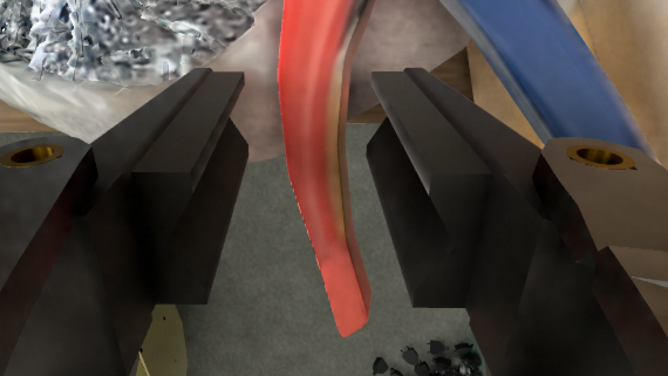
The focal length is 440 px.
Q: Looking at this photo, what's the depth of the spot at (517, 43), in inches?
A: The distance between the lens and the spot at (517, 43) is 3.6 in.
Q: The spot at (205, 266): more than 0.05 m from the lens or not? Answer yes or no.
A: Yes.
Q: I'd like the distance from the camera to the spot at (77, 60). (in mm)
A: Measured from the camera, the spot at (77, 60) is 119 mm away.
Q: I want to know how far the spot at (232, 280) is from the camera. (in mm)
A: The z-distance from the camera to the spot at (232, 280) is 924 mm.
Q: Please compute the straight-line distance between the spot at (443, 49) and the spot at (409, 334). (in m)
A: The direct distance between the spot at (443, 49) and the spot at (409, 334) works out to 0.918 m.
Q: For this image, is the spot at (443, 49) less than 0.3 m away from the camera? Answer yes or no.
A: Yes.
